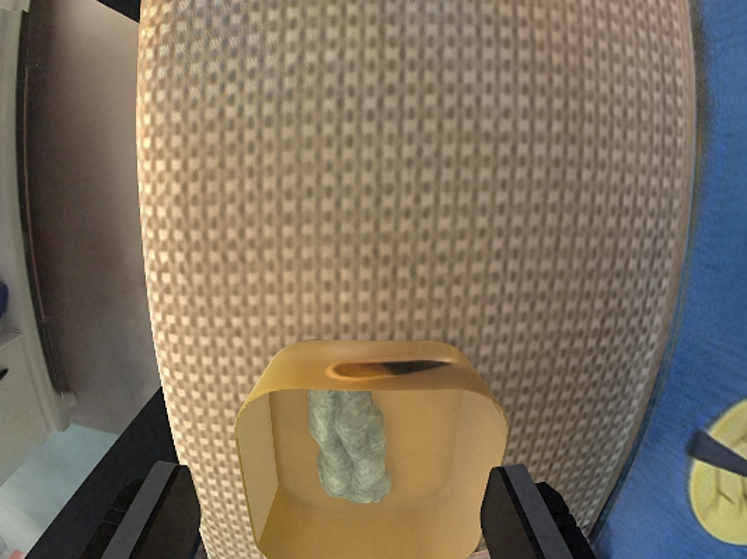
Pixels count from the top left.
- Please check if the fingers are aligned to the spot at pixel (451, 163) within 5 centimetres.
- no
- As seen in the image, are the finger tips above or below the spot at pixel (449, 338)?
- below
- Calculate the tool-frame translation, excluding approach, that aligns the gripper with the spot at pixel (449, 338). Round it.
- right: 8 centimetres / down: 7 centimetres
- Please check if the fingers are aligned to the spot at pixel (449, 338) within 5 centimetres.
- no
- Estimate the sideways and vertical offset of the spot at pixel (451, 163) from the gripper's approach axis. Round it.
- right: 8 centimetres / up: 7 centimetres
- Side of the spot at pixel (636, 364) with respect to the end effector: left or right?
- right
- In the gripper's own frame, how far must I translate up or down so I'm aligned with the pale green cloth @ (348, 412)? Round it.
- down: 11 centimetres
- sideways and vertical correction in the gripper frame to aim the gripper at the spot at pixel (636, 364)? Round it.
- right: 27 centimetres / down: 11 centimetres
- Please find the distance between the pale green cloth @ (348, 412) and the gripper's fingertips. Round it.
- approximately 23 centimetres
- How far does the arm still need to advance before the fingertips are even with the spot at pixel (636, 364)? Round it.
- approximately 22 centimetres
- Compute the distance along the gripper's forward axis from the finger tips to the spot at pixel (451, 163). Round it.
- approximately 23 centimetres
